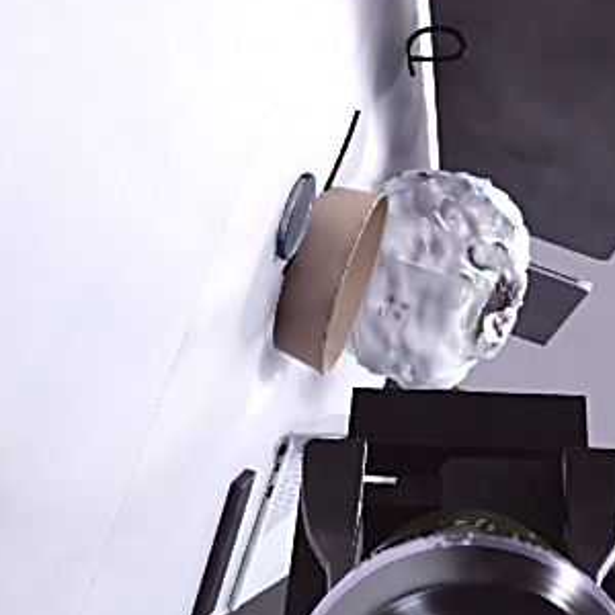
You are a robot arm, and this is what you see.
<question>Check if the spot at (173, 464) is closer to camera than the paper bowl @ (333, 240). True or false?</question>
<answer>true</answer>
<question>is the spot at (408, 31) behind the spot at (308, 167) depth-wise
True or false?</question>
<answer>true</answer>
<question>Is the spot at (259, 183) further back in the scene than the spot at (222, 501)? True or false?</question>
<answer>false</answer>
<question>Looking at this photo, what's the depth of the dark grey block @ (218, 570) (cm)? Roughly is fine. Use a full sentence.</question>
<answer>Along the camera's viewing axis, the dark grey block @ (218, 570) is 109 cm out.</answer>
